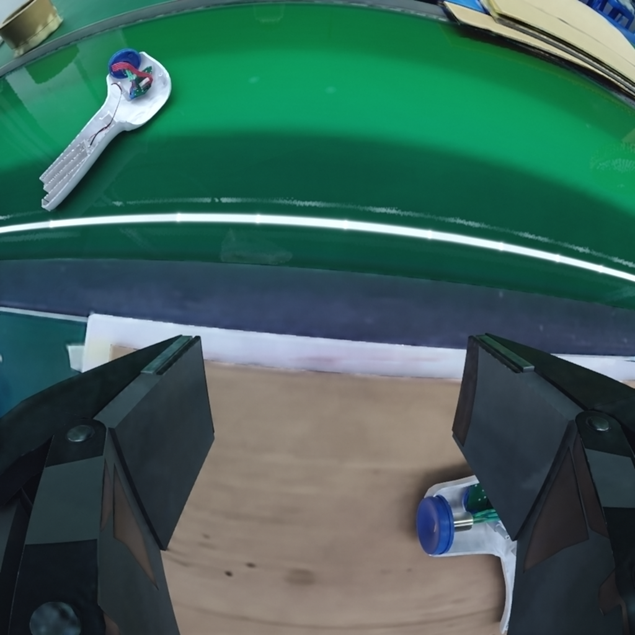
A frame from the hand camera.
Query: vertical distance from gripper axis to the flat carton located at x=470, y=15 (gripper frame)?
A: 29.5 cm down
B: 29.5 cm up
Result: B
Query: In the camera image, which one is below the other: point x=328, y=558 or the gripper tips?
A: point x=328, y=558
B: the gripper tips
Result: A
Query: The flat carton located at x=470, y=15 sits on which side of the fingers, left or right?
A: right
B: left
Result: A
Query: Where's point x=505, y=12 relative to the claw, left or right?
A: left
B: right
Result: B
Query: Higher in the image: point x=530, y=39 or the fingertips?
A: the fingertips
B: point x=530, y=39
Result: B
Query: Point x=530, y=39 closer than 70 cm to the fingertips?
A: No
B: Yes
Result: B
